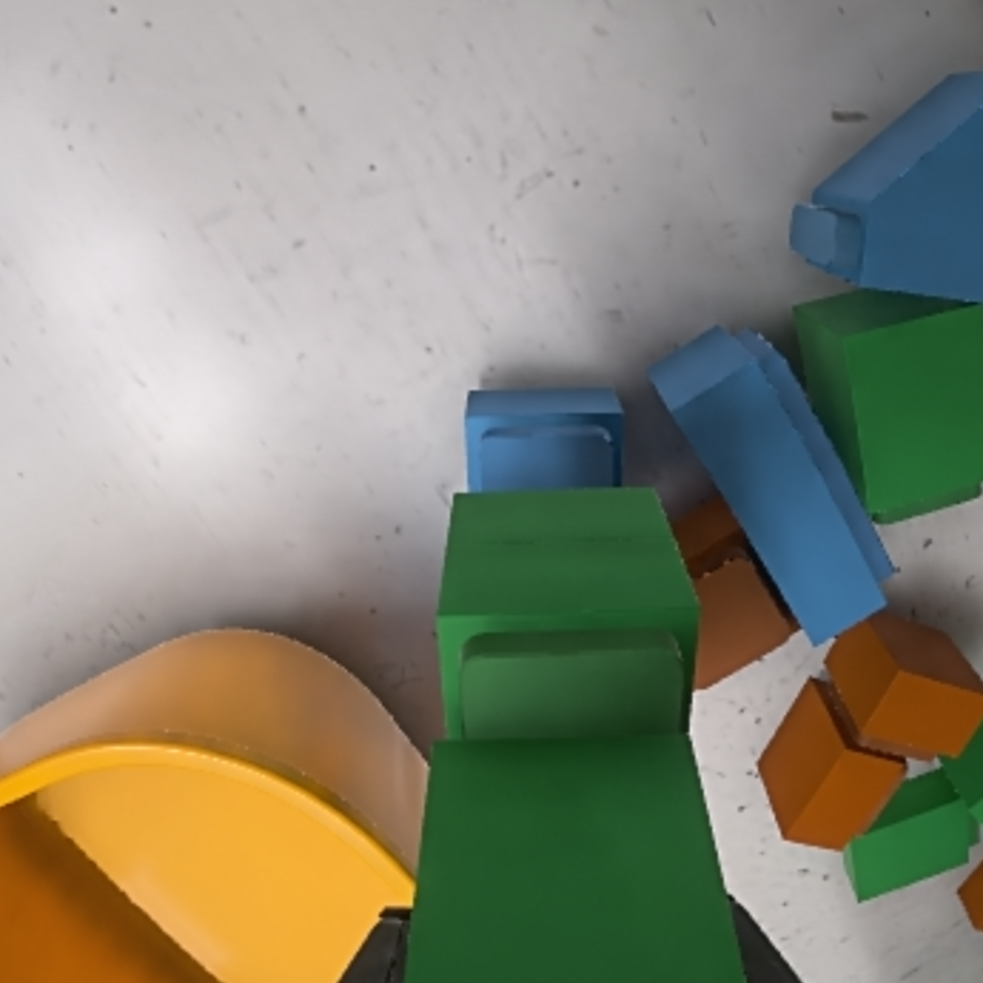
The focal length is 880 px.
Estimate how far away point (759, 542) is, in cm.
17.1
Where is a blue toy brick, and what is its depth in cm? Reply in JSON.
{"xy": [745, 431], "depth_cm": 16.0}
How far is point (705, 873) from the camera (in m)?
0.09
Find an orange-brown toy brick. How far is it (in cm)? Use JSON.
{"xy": [839, 804], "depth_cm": 20.5}
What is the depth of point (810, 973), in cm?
28.7
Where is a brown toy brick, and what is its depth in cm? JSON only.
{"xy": [927, 685], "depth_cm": 18.9}
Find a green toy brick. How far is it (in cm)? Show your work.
Pixel: (616, 622)
Endpoints: (439, 643), (697, 636)
Apparent size = sqrt((697 - 439)^2 + (643 - 636)^2) = 258 px
Actual size: about 3.1 cm
Depth = focal length * actual size / apparent size = 880 * 3.1 / 258 = 10.6 cm
